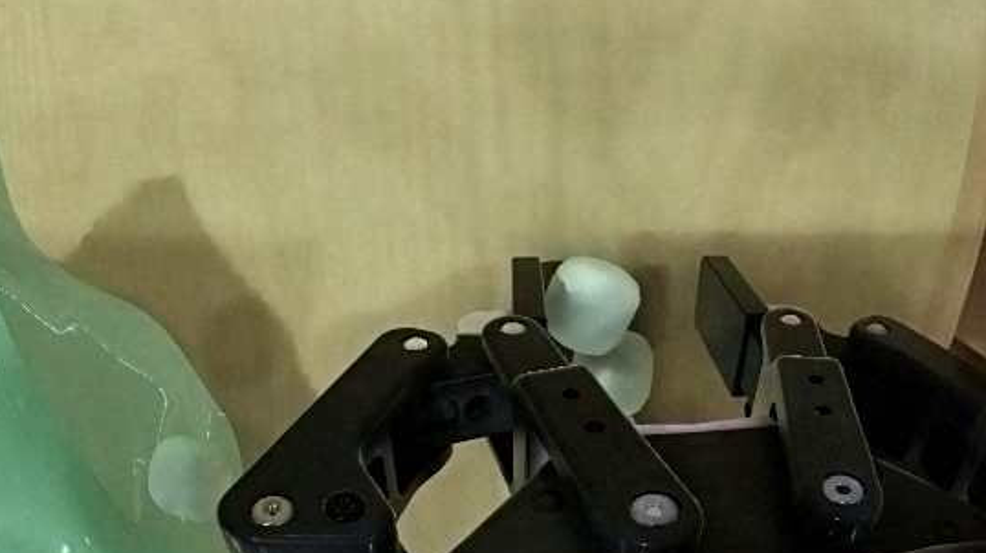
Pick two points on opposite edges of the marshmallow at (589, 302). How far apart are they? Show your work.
True span ~ 2.6 cm
Endpoints: (567, 347), (610, 262)
Apparent span = sqrt((610 - 567)**2 + (347 - 262)**2) = 95 px
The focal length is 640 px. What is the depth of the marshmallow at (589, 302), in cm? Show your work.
Distance from the camera = focal length * true span / apparent span = 640 * 2.6 / 95 = 17.5 cm
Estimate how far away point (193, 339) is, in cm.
18.6
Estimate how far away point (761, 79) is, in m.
0.168
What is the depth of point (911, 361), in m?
0.105
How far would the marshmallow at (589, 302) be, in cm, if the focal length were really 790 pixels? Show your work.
Distance from the camera = focal length * true span / apparent span = 790 * 2.6 / 95 = 21.6 cm
